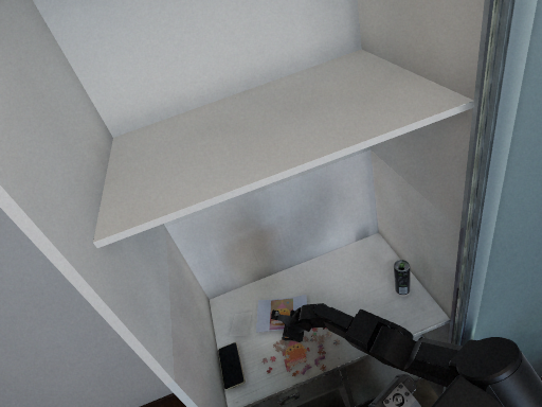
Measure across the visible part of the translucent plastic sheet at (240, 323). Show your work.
Physical span ≈ 10.1 cm
Edge pixels: (238, 335), (242, 312)
Apparent span = √((242 − 238)² + (335 − 312)²) = 23 px
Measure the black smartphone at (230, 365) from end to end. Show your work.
Physical span ≈ 15.9 cm
Edge pixels: (226, 345), (235, 386)
Apparent span = √((235 − 226)² + (386 − 345)²) = 42 px
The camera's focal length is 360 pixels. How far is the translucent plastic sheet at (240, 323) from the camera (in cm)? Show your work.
Distance = focal length × physical span / apparent span = 360 × 10.1 / 23 = 158.1 cm
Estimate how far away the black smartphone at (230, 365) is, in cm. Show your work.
Distance = focal length × physical span / apparent span = 360 × 15.9 / 42 = 136.3 cm
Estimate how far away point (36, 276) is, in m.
1.365
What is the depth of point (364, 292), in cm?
145.7
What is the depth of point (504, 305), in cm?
115.2
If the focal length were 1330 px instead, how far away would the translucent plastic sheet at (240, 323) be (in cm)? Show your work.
Distance = focal length × physical span / apparent span = 1330 × 10.1 / 23 = 584.0 cm
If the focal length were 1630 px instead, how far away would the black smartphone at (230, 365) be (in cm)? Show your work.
Distance = focal length × physical span / apparent span = 1630 × 15.9 / 42 = 617.1 cm
